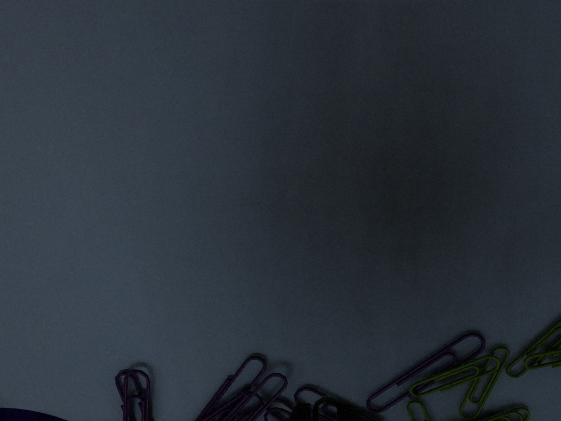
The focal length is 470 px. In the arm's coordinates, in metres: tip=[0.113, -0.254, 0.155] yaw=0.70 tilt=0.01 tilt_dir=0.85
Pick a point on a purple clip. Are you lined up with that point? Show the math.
Purple clip: pixel (126, 415)
Where the gripper would land: (318, 296)
Error right in the image ≈ -0.073 m
Error up in the image ≈ -0.047 m
Image right, in the arm's axes = (cos(yaw), sin(yaw)) = (cos(0.70), sin(0.70)) = (0.765, 0.644)
Image up, in the arm's axes = (-sin(yaw), cos(yaw)) = (-0.644, 0.765)
Move = error right × image right + error up × image up = -0.073 × (0.765, 0.644) + (-0.047) × (-0.644, 0.765) = (-0.026, -0.083) m
New position = tip + move = (0.113, -0.254) + (-0.026, -0.083) = (0.087, -0.337) m
Length of the move = √((-0.026)² + (-0.083)²) = 0.087 m
Lined up (within 0.02 m)? 0.087 ≥ 0.02, so no
